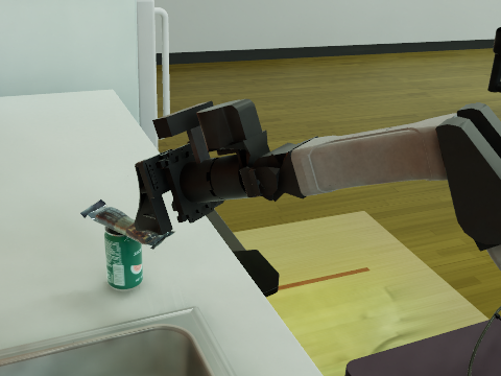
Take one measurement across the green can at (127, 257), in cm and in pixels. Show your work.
Physical size ≈ 5.5 cm
Edges: (105, 259), (141, 257)
Apparent size = √((141 − 105)² + (259 − 257)²) = 36 px
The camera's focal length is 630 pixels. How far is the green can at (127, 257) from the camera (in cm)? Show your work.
Depth = focal length × physical size / apparent size = 630 × 5.5 / 36 = 96.2 cm
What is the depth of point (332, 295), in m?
2.504
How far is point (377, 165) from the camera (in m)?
0.658
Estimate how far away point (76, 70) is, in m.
1.875
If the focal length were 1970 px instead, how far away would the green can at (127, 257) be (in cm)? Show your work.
Depth = focal length × physical size / apparent size = 1970 × 5.5 / 36 = 301.0 cm
